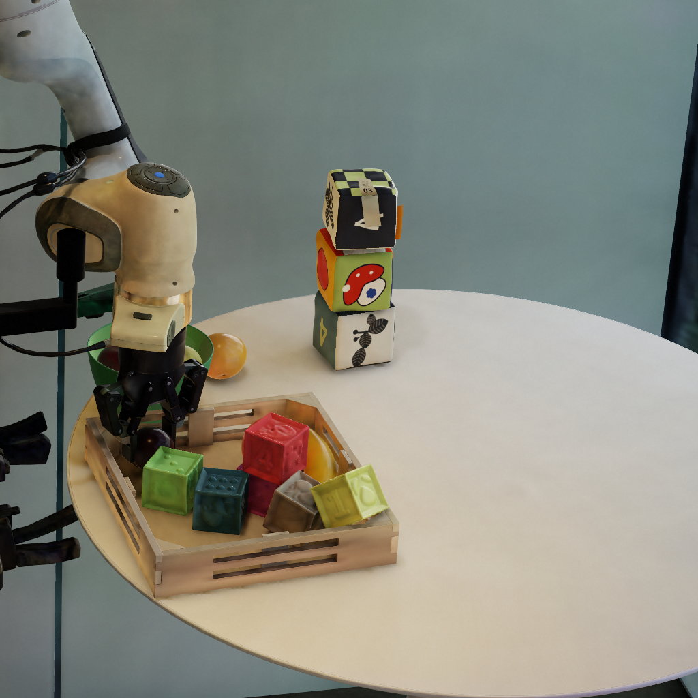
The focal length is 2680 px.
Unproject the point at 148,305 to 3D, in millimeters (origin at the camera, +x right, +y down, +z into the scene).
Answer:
(-223, -49, 2969)

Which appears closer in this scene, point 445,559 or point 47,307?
point 47,307

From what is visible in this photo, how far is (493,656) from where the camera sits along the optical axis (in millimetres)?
2840

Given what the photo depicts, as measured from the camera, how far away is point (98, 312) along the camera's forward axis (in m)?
3.04

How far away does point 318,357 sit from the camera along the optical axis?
3.39m

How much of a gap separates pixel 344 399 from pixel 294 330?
0.601 feet

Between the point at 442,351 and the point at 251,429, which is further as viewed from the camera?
the point at 442,351

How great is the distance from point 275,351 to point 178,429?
0.28 metres

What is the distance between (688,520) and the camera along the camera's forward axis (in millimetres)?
3104

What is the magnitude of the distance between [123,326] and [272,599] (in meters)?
0.34

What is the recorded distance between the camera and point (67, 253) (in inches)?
101.46

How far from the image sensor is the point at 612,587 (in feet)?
9.74

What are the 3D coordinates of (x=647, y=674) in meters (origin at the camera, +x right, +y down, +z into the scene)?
(0.316, 0.344, 2.829)

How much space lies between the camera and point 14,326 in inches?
102.15

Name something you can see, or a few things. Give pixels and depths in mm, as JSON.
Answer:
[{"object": "yellow green block", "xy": [352, 496], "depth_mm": 2933}, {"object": "red block", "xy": [275, 459], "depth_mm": 2996}, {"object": "wooden tray", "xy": [168, 570], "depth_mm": 2881}]

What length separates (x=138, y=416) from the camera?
3053 millimetres

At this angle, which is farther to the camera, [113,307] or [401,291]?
[401,291]

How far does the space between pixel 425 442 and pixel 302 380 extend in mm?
203
